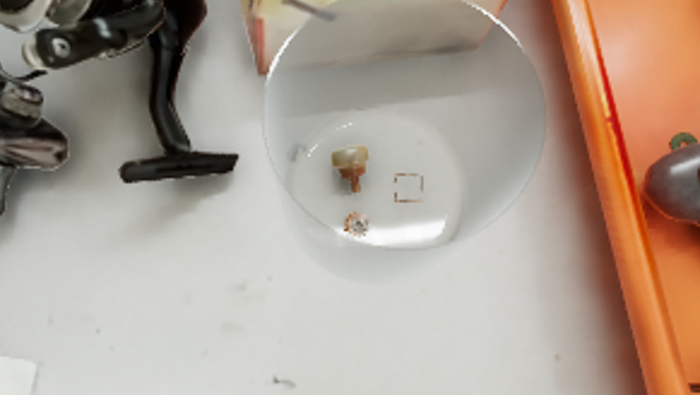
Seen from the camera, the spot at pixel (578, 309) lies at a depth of 10 in.
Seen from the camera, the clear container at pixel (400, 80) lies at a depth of 10 in.
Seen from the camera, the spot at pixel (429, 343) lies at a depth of 10 in.
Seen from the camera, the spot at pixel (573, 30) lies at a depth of 10 in.
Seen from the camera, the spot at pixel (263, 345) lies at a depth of 10 in.
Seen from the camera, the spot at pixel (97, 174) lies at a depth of 10 in.
